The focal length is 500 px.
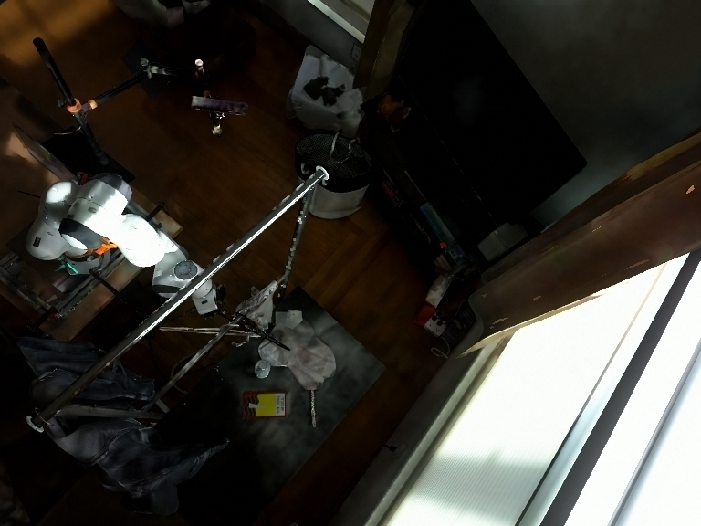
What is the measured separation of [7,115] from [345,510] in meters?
2.263

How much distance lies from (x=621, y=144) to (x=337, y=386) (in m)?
1.691

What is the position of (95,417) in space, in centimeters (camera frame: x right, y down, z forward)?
(-77.7, 47.1, 153.3)

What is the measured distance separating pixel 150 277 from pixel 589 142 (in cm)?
230.7

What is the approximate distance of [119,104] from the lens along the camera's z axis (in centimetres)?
293.4

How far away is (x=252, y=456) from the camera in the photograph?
81.61 inches

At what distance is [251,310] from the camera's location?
1.835m

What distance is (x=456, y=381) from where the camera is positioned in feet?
7.631

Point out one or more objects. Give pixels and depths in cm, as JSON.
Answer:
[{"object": "clothes rack", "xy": [77, 385], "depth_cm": 95.9}, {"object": "yellow book", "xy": [256, 401], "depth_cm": 212.4}, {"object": "floral cloth", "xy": [262, 311], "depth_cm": 198.5}]

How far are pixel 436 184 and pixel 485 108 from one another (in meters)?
0.497

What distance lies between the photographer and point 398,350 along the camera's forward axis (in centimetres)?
279.2

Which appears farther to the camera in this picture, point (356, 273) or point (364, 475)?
point (356, 273)

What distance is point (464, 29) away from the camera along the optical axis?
2.035 metres

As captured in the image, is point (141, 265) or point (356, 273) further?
point (356, 273)

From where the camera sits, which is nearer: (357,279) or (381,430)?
(381,430)

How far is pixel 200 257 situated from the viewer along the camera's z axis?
2745mm

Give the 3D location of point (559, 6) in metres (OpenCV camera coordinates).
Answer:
(0.837, -1.023, 2.012)

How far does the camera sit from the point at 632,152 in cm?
228.7
